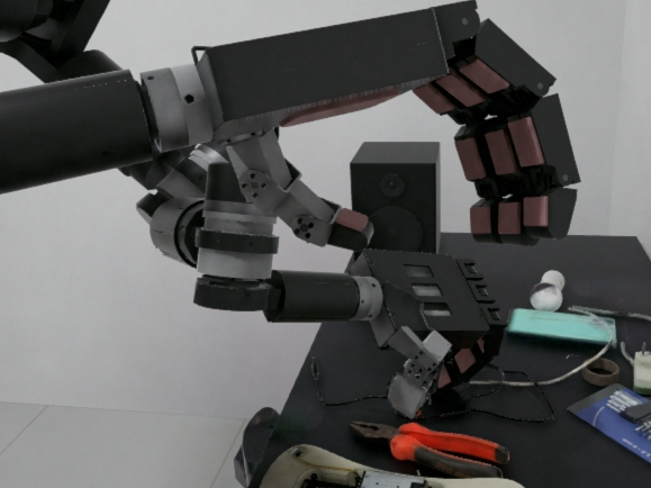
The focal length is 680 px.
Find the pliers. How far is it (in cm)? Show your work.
Location: (418, 439)
Opposite edges: (423, 464), (431, 430)
Span in the image = √((431 - 423)² + (464 - 430)²) = 35 px
Physical span ≈ 4.4 cm
Depth = focal length · physical span / span in the image = 680 · 4.4 / 35 = 85.5 cm
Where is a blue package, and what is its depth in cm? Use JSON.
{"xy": [648, 437], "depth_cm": 84.9}
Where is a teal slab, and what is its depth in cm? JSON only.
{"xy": [594, 333], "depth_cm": 108.1}
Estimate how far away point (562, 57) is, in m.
1.744
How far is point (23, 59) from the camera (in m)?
0.910
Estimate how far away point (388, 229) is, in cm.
135.9
